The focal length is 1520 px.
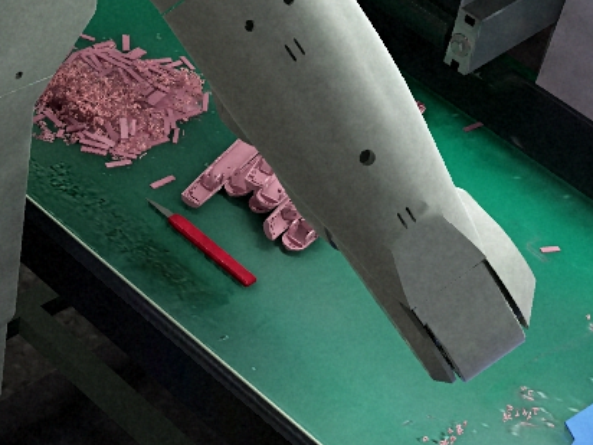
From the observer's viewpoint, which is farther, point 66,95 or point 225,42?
point 66,95

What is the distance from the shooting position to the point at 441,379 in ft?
3.572

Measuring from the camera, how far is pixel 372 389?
1441 mm

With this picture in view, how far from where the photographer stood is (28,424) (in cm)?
251.4

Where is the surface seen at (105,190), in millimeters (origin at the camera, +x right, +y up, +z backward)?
(-198, 33, -1587)

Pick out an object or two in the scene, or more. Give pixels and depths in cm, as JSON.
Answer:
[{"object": "red handled knife", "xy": [243, 275], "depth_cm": 151.6}]

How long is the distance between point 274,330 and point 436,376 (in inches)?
16.20

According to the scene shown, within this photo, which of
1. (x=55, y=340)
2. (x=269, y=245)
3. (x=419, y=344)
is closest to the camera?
(x=419, y=344)

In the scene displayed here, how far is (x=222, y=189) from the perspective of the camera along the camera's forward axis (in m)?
1.624

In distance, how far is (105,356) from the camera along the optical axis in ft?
8.722

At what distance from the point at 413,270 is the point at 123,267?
542 millimetres

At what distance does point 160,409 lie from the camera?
258.9 centimetres

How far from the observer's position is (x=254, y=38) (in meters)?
0.971

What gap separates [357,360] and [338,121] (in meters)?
0.524

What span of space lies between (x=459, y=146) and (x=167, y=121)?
0.343 m

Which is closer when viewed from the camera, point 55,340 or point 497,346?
point 497,346

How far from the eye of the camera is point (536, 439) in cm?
143.0

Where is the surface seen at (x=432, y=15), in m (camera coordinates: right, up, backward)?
(0.163, 0.249, -1.812)
